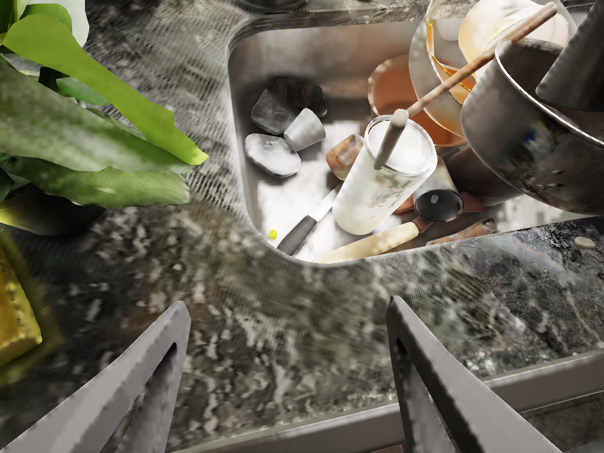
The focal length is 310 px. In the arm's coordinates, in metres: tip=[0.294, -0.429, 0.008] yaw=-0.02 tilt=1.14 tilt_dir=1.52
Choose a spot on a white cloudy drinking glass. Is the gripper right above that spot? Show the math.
White cloudy drinking glass: at (371, 202)
Where the gripper would land: (284, 334)
Offset right in the picture ≈ 0.084 m
Offset up in the picture ≈ 0.129 m
Picture right, in the arm's axes = (cos(yaw), sin(yaw)) = (cos(-0.02), sin(-0.02)) = (1.000, -0.020)
Picture up, in the arm's axes = (-sin(yaw), cos(yaw)) = (0.020, 1.000)
Move = offset right × picture right + offset up × picture up = 0.084 × (1.000, -0.020) + 0.129 × (0.020, 1.000) = (0.087, 0.127) m
Target = tip + move = (0.294, -0.429) + (0.087, 0.127) = (0.381, -0.302) m
Length of the move = √(0.087² + 0.127²) = 0.154 m
Lined up (within 0.02 m)? 0.154 ≥ 0.02, so no
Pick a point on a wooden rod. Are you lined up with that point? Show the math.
Wooden rod: at (465, 73)
Where the gripper would land: (284, 334)
Offset right in the picture ≈ 0.188 m
Offset up in the picture ≈ 0.265 m
Picture right, in the arm's axes = (cos(yaw), sin(yaw)) = (cos(-0.02), sin(-0.02)) = (1.000, -0.020)
Picture up, in the arm's axes = (-sin(yaw), cos(yaw)) = (0.020, 1.000)
Move = offset right × picture right + offset up × picture up = 0.188 × (1.000, -0.020) + 0.265 × (0.020, 1.000) = (0.193, 0.261) m
Target = tip + move = (0.294, -0.429) + (0.193, 0.261) = (0.487, -0.168) m
Length of the move = √(0.193² + 0.261²) = 0.325 m
Lined up (within 0.02 m)? 0.325 ≥ 0.02, so no
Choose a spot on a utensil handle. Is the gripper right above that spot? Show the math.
Utensil handle: at (399, 118)
Where the gripper would land: (284, 334)
Offset right in the picture ≈ 0.069 m
Offset up in the picture ≈ 0.120 m
Picture right, in the arm's axes = (cos(yaw), sin(yaw)) = (cos(-0.02), sin(-0.02)) = (1.000, -0.020)
Picture up, in the arm's axes = (-sin(yaw), cos(yaw)) = (0.020, 1.000)
Move = offset right × picture right + offset up × picture up = 0.069 × (1.000, -0.020) + 0.120 × (0.020, 1.000) = (0.071, 0.119) m
Target = tip + move = (0.294, -0.429) + (0.071, 0.119) = (0.365, -0.310) m
Length of the move = √(0.071² + 0.119²) = 0.139 m
Lined up (within 0.02 m)? 0.139 ≥ 0.02, so no
